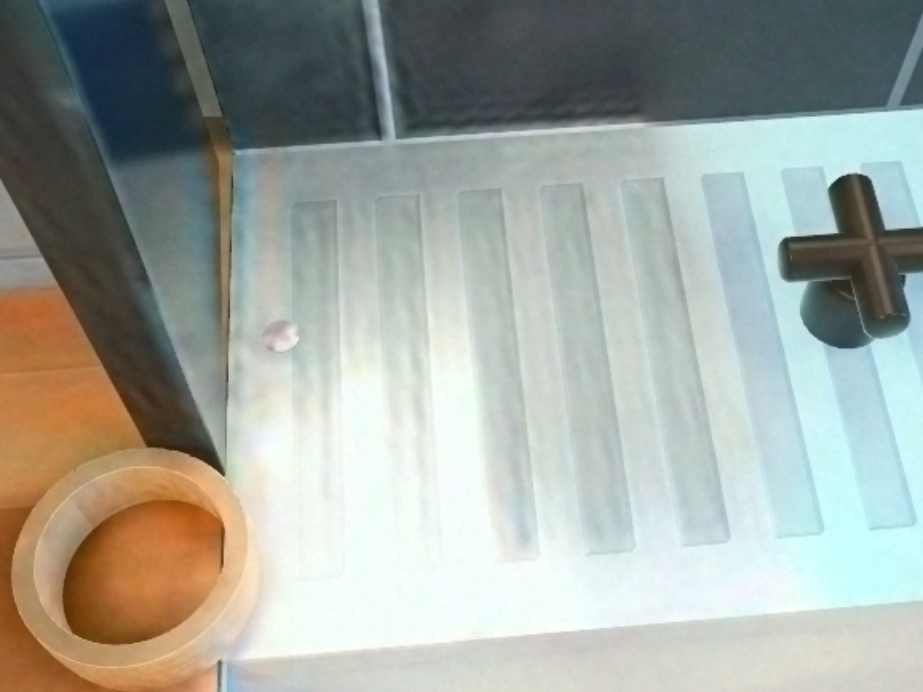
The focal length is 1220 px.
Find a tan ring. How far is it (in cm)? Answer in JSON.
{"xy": [43, 579], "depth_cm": 21.4}
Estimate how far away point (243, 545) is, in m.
0.213
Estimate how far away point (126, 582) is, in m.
0.226
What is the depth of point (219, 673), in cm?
21.8
